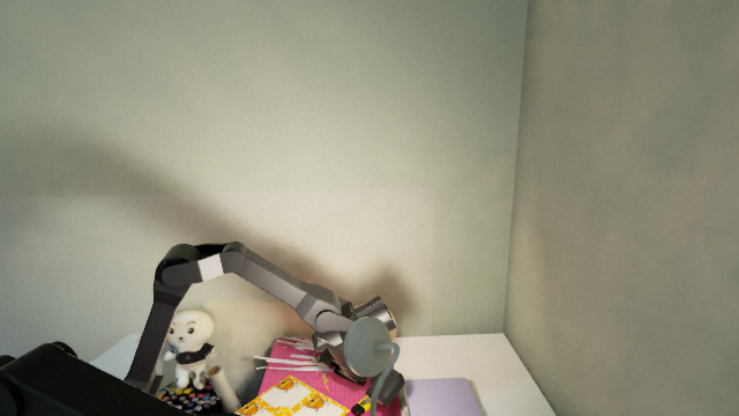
Seen from the camera, the pink cutting mat near (346, 392) lies at a depth of 892 millimetres.
Seen from the camera, the white plush doll near (194, 354) lies at a depth of 1032 millimetres.
Seen from the camera, the white paper roll near (216, 373) lies at a depth of 976 millimetres.
